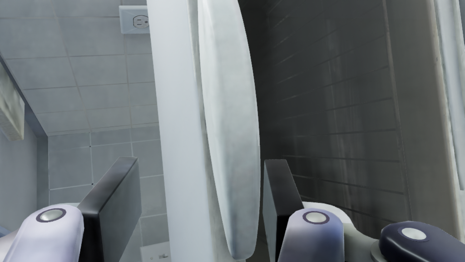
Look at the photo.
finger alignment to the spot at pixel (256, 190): right 0.8 in, then down 0.6 in
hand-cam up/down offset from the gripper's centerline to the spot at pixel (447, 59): up 1.3 in
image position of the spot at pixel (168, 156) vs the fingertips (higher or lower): higher
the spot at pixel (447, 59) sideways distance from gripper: right 5.8 in
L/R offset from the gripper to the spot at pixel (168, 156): left 1.8 in
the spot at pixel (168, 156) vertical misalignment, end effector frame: down 2.4 in
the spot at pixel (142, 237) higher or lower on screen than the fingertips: lower
